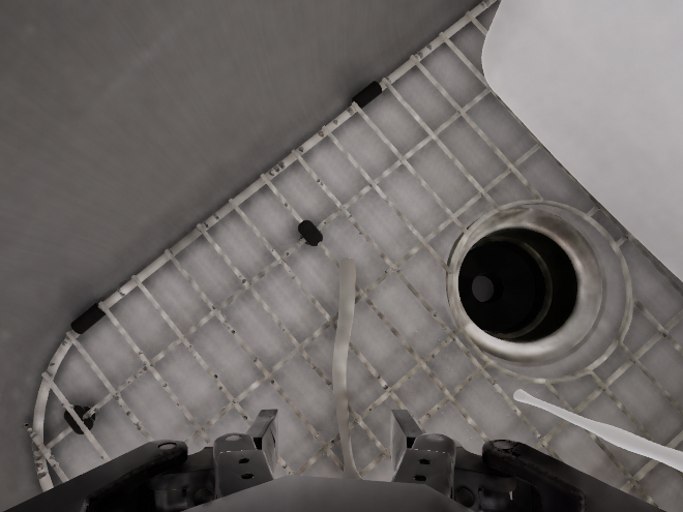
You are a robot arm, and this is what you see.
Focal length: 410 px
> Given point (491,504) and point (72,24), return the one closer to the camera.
point (491,504)
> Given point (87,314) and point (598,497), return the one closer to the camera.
point (598,497)
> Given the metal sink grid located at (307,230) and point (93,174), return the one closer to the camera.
point (93,174)
